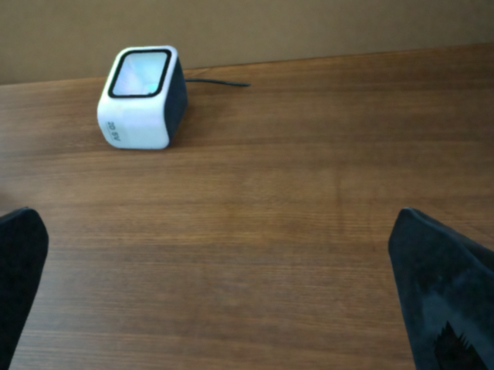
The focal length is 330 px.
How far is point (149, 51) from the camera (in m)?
0.435
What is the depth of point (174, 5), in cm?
52.5
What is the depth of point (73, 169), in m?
0.412
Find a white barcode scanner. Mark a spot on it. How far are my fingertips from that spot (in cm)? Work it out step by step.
Where the fingertips would meet: at (220, 229), depth ≈ 8.7 cm
White barcode scanner: at (153, 121), depth ≈ 39.3 cm
Ahead = object depth - fingertip depth = 39.3 - 8.7 = 30.6 cm
Right of the fingertips ≈ -10.5 cm
Down from the fingertips ≈ -8.8 cm
Total distance = √(ahead² + right² + down²) = √(30.6² + (-10.5)² + (-8.8)²) = 33.5 cm
